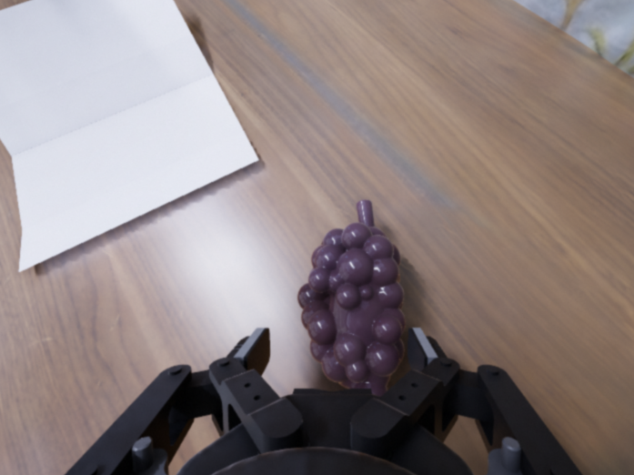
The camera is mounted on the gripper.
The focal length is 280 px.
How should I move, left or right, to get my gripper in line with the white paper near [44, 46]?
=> left
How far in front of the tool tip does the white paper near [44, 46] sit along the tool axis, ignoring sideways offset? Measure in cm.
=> approximately 13.4cm
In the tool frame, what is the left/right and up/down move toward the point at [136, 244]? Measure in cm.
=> 18.3cm left, 5.1cm up
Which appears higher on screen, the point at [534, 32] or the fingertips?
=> the point at [534, 32]
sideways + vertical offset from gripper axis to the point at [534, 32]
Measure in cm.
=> 22.2cm right, 28.8cm up
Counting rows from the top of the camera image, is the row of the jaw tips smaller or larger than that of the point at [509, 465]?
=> smaller
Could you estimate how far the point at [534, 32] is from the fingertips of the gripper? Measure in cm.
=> approximately 40.4cm
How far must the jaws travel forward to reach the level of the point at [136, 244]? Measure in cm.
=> approximately 7.5cm
